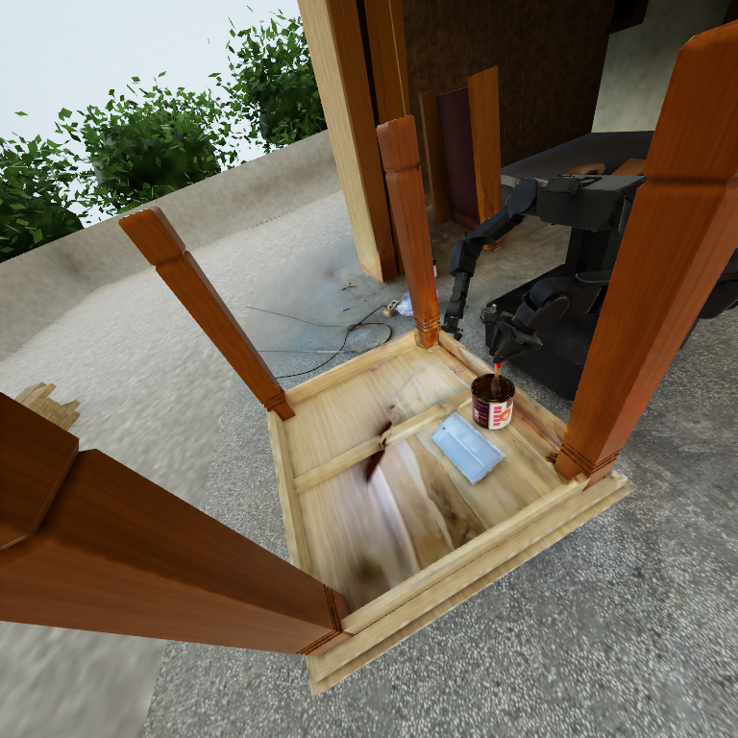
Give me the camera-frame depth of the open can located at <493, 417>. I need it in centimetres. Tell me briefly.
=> Approximately 75.3 cm.
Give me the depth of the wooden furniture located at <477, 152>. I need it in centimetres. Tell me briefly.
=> Approximately 182.2 cm.
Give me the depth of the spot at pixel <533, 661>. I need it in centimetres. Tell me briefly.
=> Approximately 72.4 cm.
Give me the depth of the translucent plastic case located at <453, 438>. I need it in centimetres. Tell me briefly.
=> Approximately 77.8 cm.
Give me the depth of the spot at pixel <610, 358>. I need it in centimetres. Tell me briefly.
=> Approximately 41.4 cm.
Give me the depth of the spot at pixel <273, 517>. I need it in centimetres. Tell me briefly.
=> Approximately 121.7 cm.
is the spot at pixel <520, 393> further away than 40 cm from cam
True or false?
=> true
